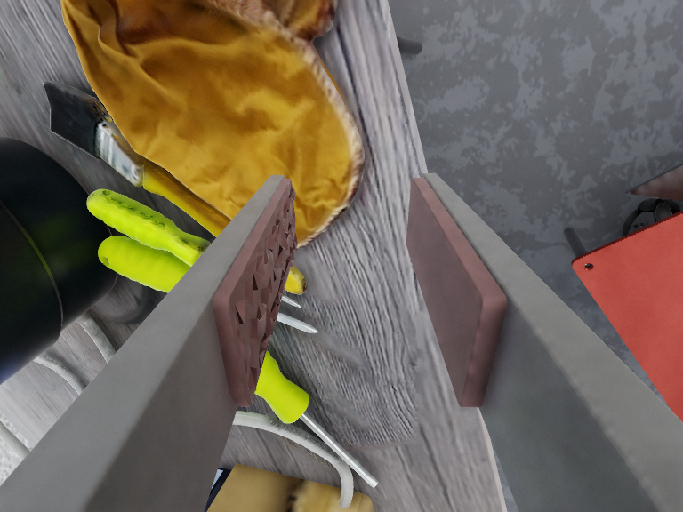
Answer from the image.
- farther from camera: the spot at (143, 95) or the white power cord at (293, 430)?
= white power cord at (293, 430)
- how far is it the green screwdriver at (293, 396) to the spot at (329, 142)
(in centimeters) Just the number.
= 17
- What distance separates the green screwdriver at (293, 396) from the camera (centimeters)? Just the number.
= 23
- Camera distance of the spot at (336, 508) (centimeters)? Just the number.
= 28
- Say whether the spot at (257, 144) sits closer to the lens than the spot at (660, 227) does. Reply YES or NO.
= YES
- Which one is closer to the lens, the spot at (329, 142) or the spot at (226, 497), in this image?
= spot at (329, 142)
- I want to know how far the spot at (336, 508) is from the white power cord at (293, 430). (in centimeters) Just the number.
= 9
